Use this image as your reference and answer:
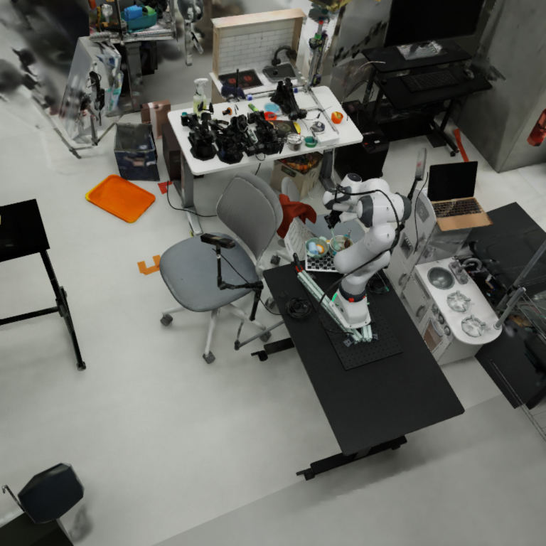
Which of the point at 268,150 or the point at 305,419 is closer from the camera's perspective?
the point at 305,419

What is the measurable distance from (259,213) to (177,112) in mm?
1203

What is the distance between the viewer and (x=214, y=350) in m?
3.538

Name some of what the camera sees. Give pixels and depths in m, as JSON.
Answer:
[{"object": "keyboard", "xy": [432, 80], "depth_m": 4.209}, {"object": "dark bin", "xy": [132, 151], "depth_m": 4.166}, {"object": "laptop", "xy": [458, 195], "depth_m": 3.300}, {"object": "orange tray", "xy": [118, 192], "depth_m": 4.199}]

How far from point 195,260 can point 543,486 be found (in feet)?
7.547

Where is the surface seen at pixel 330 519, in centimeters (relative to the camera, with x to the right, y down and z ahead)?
(29.6, 127.5, 301.6)

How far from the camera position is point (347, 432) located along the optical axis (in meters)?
2.503

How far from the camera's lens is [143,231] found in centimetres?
403.6

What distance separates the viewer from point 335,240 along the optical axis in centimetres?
294.3

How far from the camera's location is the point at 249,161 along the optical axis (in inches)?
142.30

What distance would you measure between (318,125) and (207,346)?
1.606 m

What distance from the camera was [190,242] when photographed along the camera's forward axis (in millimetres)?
3303

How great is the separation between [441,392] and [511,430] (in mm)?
1051

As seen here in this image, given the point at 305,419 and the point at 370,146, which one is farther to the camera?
the point at 370,146

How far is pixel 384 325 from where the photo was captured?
282.4 cm

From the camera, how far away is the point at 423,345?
279.5cm

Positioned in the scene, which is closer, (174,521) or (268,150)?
(174,521)

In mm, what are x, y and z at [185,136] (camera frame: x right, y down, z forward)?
(-557, -868, 3698)
